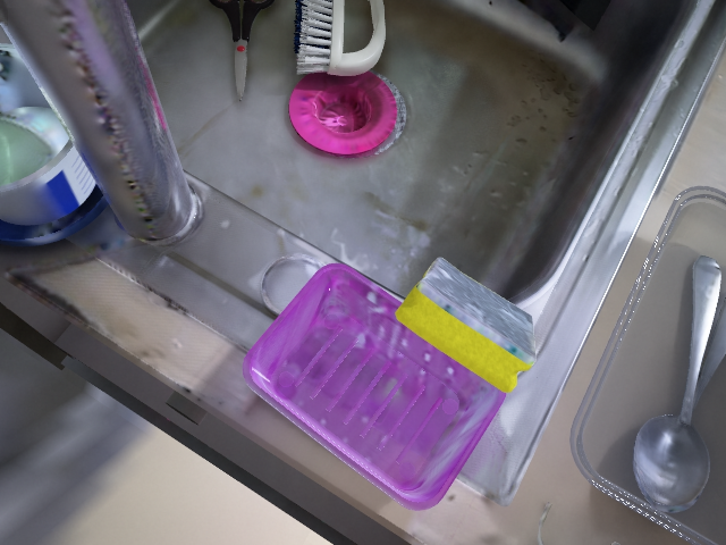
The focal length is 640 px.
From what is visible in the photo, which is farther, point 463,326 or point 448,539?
point 448,539

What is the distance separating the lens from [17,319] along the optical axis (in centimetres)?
107.5

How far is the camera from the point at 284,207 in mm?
594

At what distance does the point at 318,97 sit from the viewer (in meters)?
0.643

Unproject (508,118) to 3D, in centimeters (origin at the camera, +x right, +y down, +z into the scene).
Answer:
(15.0, -15.8, 65.5)

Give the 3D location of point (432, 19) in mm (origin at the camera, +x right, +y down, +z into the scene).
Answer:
(76, -277, 697)

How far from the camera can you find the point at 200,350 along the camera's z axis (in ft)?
1.236

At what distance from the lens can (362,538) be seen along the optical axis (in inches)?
43.21

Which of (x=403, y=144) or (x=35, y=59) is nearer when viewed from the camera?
(x=35, y=59)

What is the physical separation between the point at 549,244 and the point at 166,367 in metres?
0.283

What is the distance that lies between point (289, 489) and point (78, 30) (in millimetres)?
1003

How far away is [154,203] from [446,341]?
0.592ft

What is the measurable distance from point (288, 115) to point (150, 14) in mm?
180

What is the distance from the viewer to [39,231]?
39.1cm

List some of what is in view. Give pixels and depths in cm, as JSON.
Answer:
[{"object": "chrome tap", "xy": [132, 169], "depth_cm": 32.3}, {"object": "pink sponge holder", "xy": [406, 392], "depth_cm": 37.1}, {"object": "steel spoons", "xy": [709, 366], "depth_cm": 39.1}, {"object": "steel spoon", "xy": [672, 479], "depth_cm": 35.6}, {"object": "scissors", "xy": [239, 60], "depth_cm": 64.7}, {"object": "white scrub brush", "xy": [324, 52], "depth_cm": 61.5}]

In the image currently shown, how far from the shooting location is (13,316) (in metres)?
1.059

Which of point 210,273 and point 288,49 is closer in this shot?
point 210,273

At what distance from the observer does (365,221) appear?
0.596 metres
